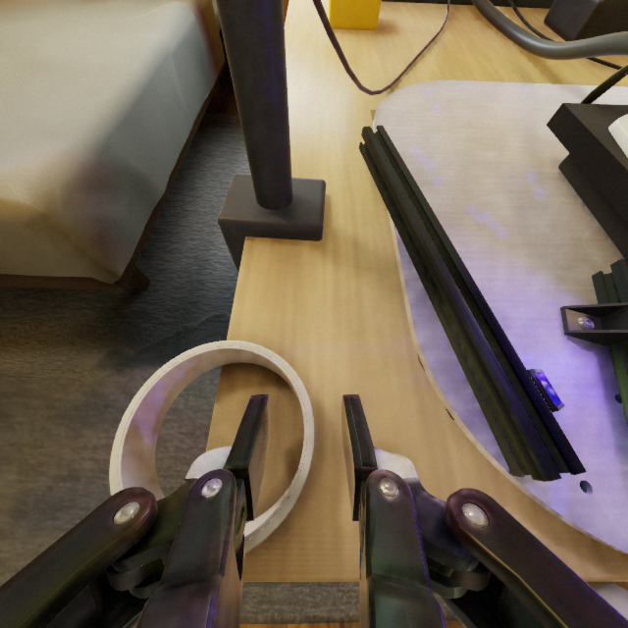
Input: Say whether the point at <59, 407> is located less than 49 cm from the camera that shot this. Yes or no?
Output: no
Input: Say whether the point at <601, 238> is located less than 40 cm from the camera that shot this. Yes or no?
Output: yes
Input: Say whether the point at <375, 331> is located less than 20 cm from the camera that shot this. Yes or no?
Output: yes
Input: Say whether the point at <441, 353> is located less than 21 cm from the camera that shot this. Yes or no?
Output: yes
Input: Say whether the point at <624, 356> is located less than 6 cm from the camera that shot this. Yes or no?
Output: no
Input: Say whether the point at <274, 398> is located less than 6 cm from the camera that shot this. Yes or no?
Output: no
Input: What's the range from the camera to the point at <357, 296>?
Output: about 16.7 cm
